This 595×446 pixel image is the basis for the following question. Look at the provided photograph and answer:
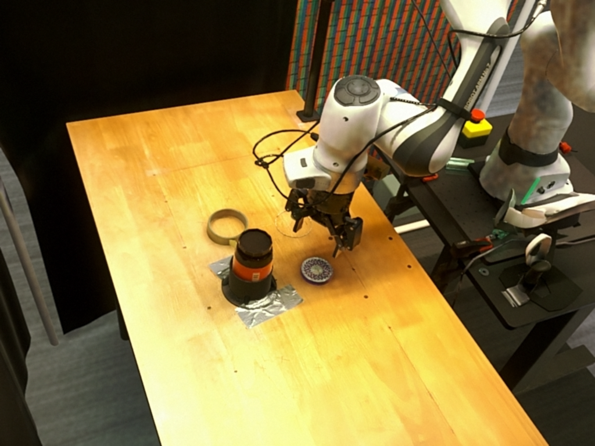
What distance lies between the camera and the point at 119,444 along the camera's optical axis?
1750 mm

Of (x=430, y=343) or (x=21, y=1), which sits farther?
(x=21, y=1)

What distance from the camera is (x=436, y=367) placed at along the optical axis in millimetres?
1070

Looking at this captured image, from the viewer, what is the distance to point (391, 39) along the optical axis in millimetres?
1989

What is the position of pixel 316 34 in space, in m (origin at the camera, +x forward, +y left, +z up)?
(1.361, -0.043, 0.432)

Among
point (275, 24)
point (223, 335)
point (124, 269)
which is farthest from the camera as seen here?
point (275, 24)

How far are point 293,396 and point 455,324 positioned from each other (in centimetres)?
35.8

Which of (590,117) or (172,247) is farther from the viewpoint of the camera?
(590,117)

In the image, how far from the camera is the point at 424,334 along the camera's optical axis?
1116mm

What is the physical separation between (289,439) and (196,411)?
0.511 feet

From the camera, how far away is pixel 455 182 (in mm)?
1441

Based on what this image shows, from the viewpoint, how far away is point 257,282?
106.7cm

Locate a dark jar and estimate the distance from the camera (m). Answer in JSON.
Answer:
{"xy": [257, 249], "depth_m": 1.038}

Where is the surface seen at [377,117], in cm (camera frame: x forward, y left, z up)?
(88.6, -12.0, 15.7)

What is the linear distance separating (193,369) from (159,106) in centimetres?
81.8

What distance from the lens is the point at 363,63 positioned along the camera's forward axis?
2005mm

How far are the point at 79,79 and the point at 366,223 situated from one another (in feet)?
2.43

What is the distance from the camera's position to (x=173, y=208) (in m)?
1.25
